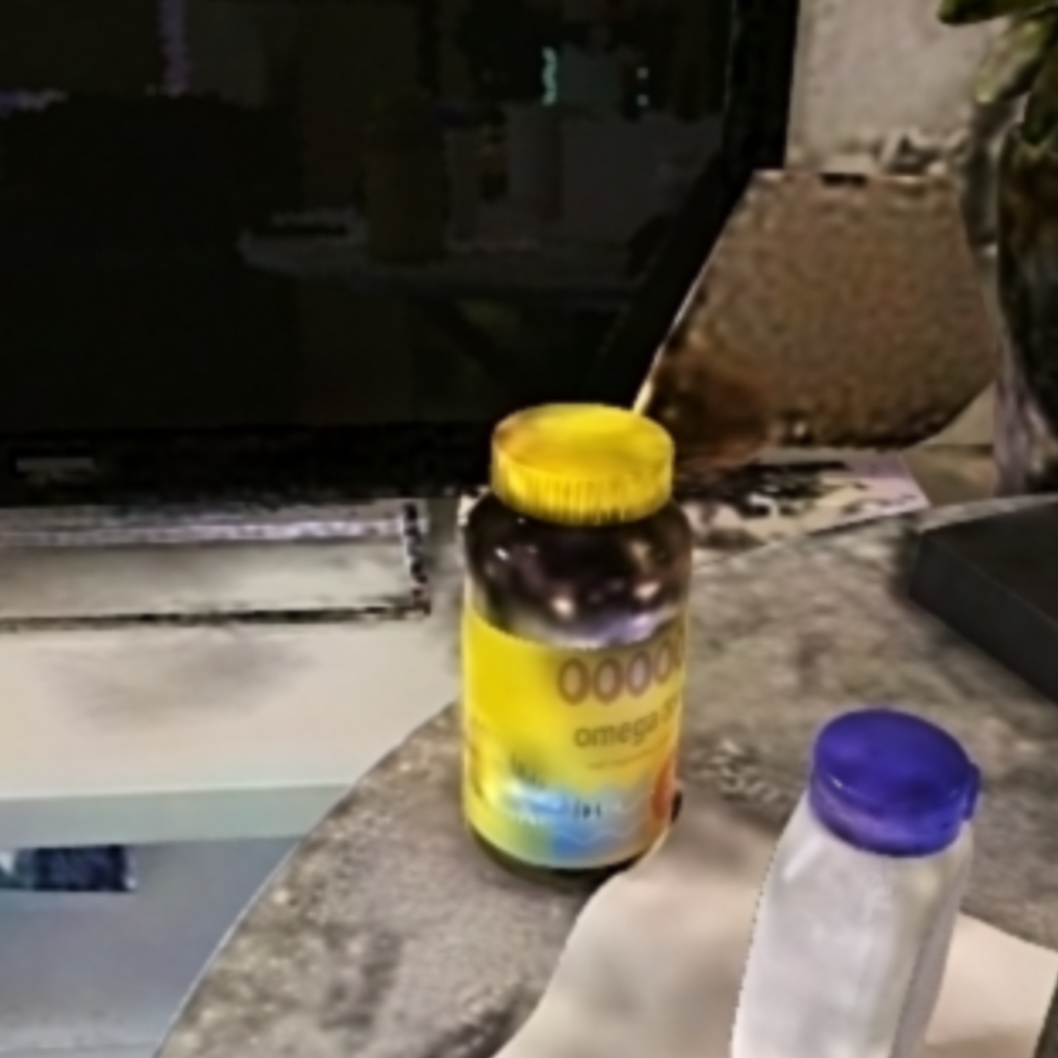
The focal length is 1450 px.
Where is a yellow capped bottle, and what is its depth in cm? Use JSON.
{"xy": [581, 629], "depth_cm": 46.1}
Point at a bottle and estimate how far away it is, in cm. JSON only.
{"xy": [873, 978], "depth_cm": 35.6}
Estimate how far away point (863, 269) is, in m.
0.900
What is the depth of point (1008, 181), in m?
0.908
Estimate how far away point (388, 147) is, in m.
0.916
